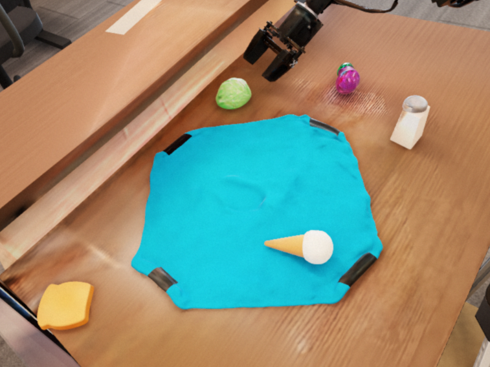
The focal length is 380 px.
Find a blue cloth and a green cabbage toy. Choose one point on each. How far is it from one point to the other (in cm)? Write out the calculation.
Blue cloth: pixel (232, 188), depth ≈ 53.2 cm
Green cabbage toy: pixel (229, 96), depth ≈ 62.6 cm
Difference across the image ≈ 15.2 cm
Depth difference = 62.6 − 53.2 = 9.4 cm
Straight-line distance = √(difference across the image² + depth difference²) = √(15.2² + 9.4²) = 17.9 cm
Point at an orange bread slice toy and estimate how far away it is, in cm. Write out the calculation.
Pixel: (54, 310)
Edge pixels: (38, 305), (89, 305)
Apparent size = 89 − 38 = 51 px
True size ≈ 6.3 cm
Depth = focal length × true size ÷ apparent size = 380 × 6.3 ÷ 51 = 46.9 cm
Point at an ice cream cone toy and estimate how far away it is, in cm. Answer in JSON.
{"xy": [315, 242], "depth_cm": 41.7}
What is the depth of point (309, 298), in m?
0.416
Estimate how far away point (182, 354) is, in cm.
40.7
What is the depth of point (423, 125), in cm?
50.8
